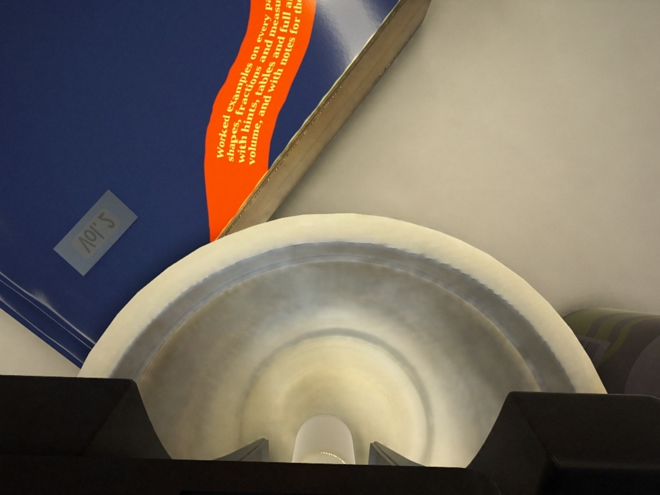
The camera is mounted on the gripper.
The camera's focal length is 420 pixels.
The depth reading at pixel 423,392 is 16.6 cm.
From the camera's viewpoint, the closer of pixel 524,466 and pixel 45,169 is pixel 524,466.
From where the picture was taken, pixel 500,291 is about 11.3 cm away.
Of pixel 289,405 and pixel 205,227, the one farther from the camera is pixel 289,405.
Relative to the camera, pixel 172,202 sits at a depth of 13.2 cm.
